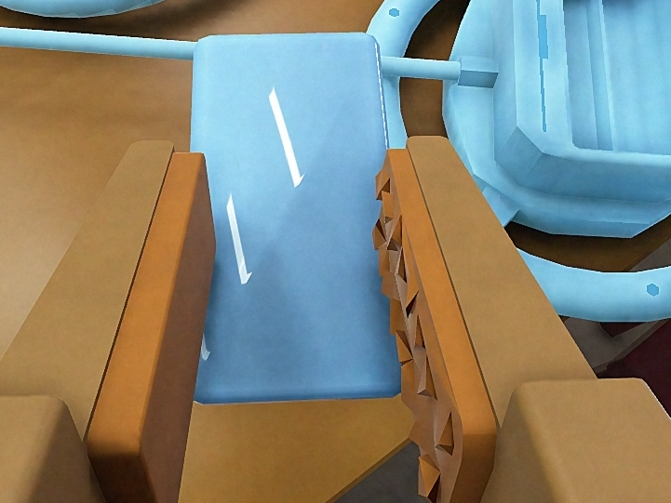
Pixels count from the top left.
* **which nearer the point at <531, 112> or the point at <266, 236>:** the point at <266, 236>
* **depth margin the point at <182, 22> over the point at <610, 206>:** 32 mm
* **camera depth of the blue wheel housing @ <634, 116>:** 133 mm
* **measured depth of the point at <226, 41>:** 81 mm
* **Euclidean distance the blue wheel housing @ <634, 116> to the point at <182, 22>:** 111 mm
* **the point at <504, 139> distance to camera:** 125 mm
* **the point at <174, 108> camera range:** 149 mm
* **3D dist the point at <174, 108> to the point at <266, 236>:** 91 mm
